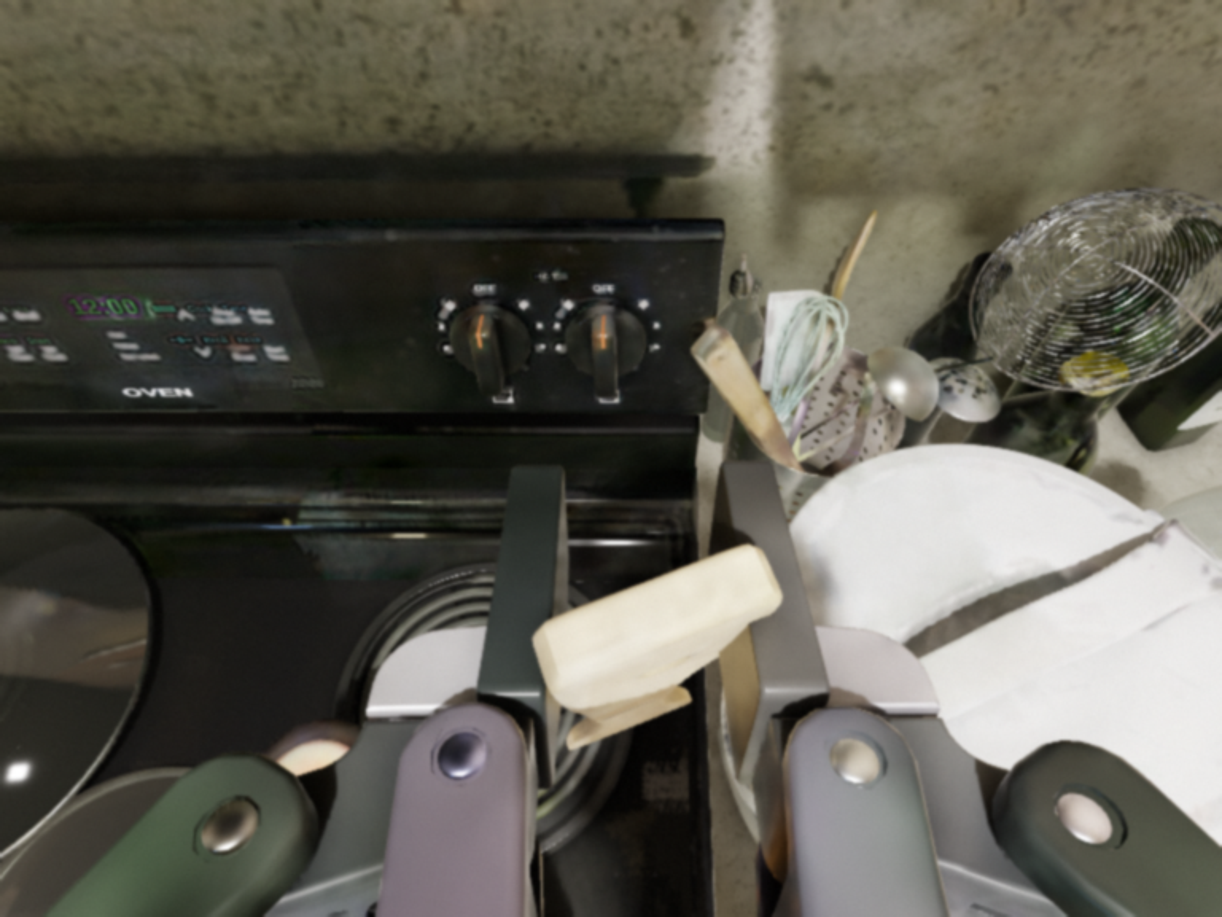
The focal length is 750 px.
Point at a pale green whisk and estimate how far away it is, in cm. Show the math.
Pixel: (785, 406)
Edges: (776, 345), (823, 375)
Size in the image = √((823 − 776)² + (375 − 345)²) = 56 px
True size ≈ 4.2 cm
Depth = focal length × true size / size in the image = 750 × 4.2 / 56 = 56.2 cm
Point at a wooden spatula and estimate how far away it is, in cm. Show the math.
Pixel: (677, 631)
Edges: (548, 688), (781, 599)
Size in the image = √((781 − 548)² + (688 − 599)²) = 249 px
True size ≈ 2.5 cm
Depth = focal length × true size / size in the image = 750 × 2.5 / 249 = 7.5 cm
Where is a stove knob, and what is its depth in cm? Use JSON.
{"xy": [611, 344], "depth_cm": 44.0}
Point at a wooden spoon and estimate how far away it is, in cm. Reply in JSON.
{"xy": [840, 279], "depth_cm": 52.0}
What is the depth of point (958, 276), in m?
0.596
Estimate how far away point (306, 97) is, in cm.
47.3
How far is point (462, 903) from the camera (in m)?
0.059
